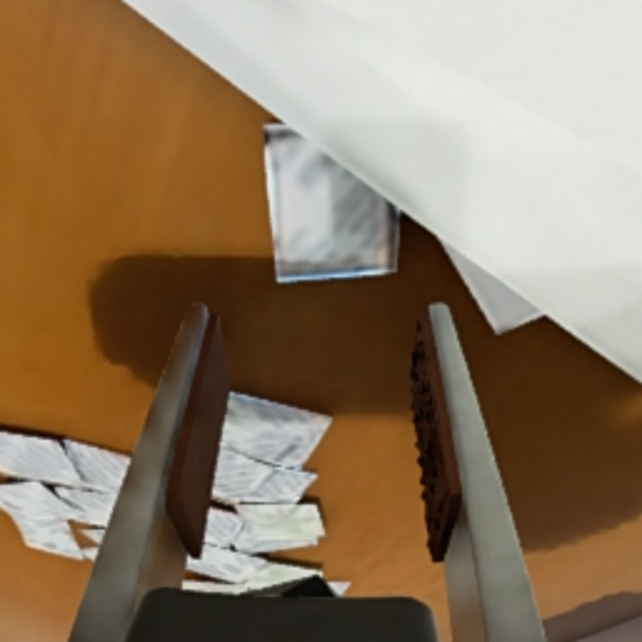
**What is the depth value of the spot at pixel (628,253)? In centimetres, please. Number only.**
13.4

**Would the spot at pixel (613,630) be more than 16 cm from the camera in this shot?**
yes

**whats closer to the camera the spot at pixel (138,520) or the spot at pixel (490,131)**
spot at pixel (138,520)

